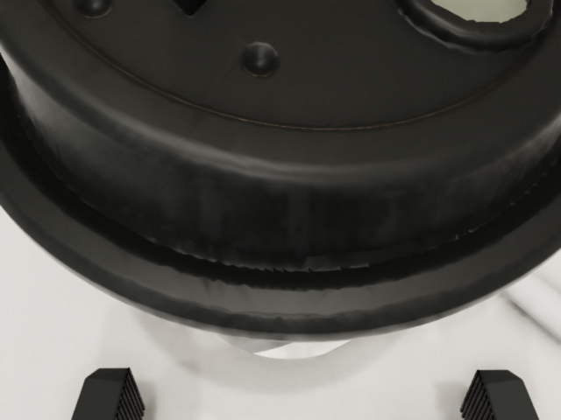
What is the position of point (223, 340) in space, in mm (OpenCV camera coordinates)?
(-16, 35, 140)

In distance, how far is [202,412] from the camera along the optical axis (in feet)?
0.43

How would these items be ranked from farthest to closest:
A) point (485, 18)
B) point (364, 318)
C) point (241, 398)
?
point (241, 398)
point (485, 18)
point (364, 318)

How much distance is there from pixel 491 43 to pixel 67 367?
129 mm

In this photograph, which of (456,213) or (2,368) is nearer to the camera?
(456,213)

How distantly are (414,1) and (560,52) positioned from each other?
15 mm

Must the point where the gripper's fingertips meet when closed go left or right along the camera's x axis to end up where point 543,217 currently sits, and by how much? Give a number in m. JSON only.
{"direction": "right", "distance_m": 0.022}

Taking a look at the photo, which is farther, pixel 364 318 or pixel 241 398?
pixel 241 398

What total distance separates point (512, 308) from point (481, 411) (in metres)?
0.05

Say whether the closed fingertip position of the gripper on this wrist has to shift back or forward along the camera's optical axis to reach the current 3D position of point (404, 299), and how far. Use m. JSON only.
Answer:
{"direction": "back", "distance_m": 0.065}

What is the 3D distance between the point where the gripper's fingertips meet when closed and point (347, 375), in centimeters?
2.6

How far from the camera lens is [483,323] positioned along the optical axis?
14.2cm

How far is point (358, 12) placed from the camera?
0.05 metres

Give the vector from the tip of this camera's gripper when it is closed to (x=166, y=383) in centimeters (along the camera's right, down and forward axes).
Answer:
(-3.5, 0.8, 2.1)

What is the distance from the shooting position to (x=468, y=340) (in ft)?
0.46

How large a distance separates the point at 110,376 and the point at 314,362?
55 millimetres

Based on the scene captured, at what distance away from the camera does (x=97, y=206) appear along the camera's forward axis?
56 millimetres

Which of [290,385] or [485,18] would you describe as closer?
[485,18]

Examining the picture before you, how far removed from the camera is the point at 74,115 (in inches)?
1.73

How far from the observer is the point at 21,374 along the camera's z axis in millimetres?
136

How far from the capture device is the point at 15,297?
0.15 m

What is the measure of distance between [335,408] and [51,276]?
87 millimetres

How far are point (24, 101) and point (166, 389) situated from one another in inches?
3.78

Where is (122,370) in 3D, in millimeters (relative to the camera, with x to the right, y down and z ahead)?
(-33, 33, 107)

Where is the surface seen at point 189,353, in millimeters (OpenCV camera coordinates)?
(-24, 39, 138)

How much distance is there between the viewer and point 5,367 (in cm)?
13.7

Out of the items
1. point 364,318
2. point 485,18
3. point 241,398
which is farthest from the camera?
point 241,398
